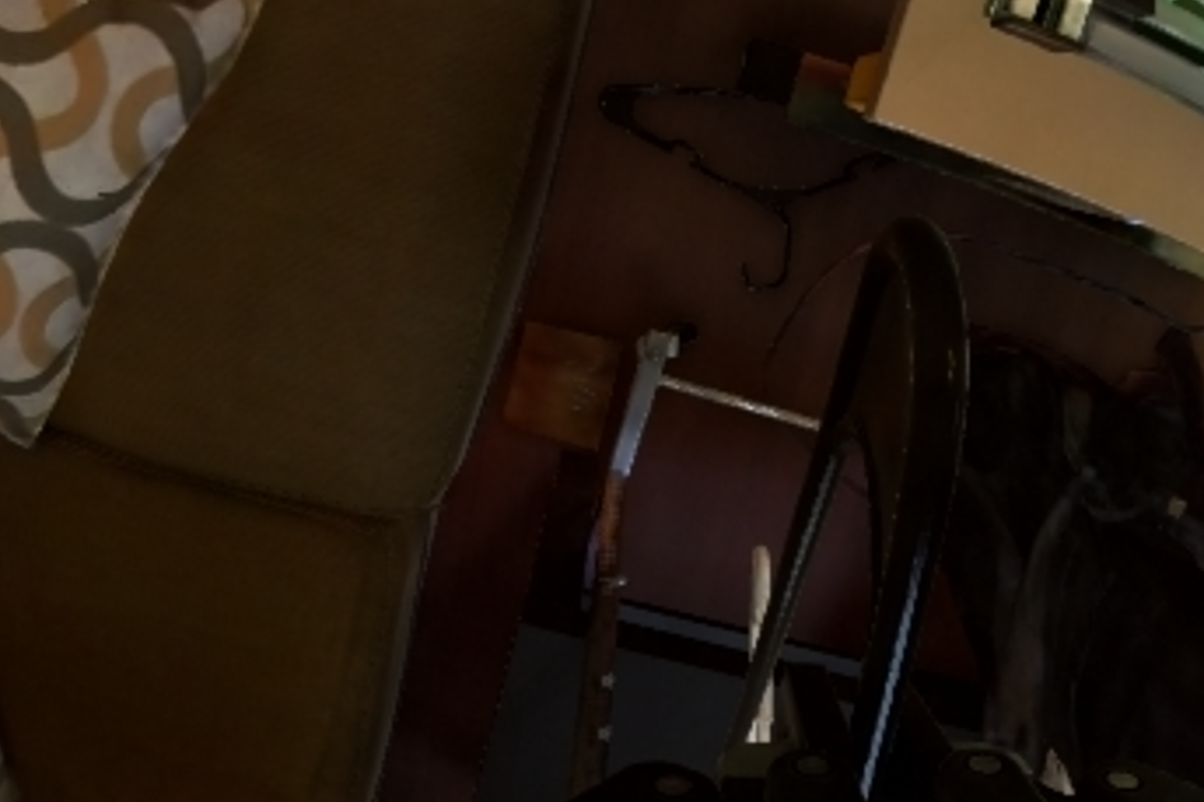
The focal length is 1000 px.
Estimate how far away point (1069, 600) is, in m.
0.976
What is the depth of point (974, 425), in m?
1.084
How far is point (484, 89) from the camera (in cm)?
68.0
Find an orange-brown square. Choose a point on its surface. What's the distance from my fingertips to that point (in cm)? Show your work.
Where the fingertips would meet: at (838, 716), depth ≈ 16.9 cm
Orange-brown square: at (554, 376), depth ≈ 118.2 cm
Forward = object depth - fingertip depth = 118.2 - 16.9 = 101.3 cm
Right of the fingertips ≈ -13.0 cm
Down from the fingertips ≈ -22.6 cm
Distance = √(forward² + right² + down²) = √(101.3² + (-13.0)² + (-22.6)²) = 104.6 cm
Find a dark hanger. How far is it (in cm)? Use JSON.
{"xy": [901, 429], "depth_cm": 12.7}
